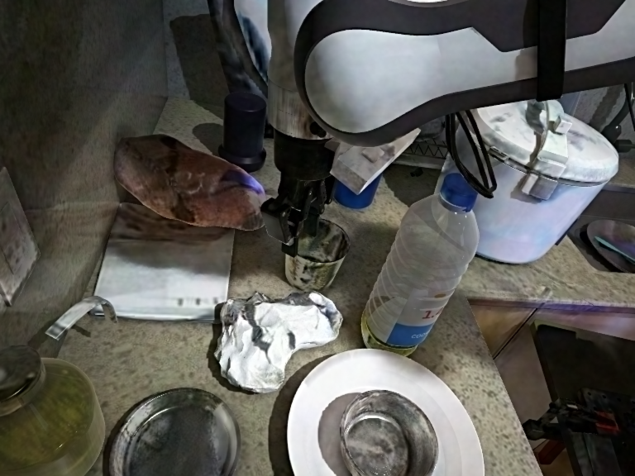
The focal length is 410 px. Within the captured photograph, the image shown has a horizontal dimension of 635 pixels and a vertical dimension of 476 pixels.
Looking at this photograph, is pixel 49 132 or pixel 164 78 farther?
pixel 164 78

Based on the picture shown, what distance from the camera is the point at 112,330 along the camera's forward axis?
55.5 centimetres

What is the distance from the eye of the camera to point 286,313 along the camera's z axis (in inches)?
21.90

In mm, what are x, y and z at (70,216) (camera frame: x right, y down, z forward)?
(-312, -27, 523)

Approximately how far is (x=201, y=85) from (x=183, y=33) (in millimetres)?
126

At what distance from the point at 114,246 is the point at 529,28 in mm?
622

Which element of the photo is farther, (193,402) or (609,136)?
(609,136)

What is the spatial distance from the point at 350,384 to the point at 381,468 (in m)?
0.105

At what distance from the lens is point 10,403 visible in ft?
1.077

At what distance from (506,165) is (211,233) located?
505mm

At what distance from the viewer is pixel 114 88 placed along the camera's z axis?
0.649 meters

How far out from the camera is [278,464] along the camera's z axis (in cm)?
47.0

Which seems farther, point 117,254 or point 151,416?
point 117,254

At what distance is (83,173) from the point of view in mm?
554

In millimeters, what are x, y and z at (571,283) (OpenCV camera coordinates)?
(496, 88, 807)

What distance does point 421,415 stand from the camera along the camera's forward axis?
0.496 meters

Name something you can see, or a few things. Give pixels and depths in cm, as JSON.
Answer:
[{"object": "small silver metal bowl", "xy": [383, 430], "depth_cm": 51.4}, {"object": "clear plastic bottle", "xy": [416, 285], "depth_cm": 49.1}, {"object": "black cylindrical container", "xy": [250, 151], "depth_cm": 85.3}]

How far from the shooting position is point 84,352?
1.723 feet
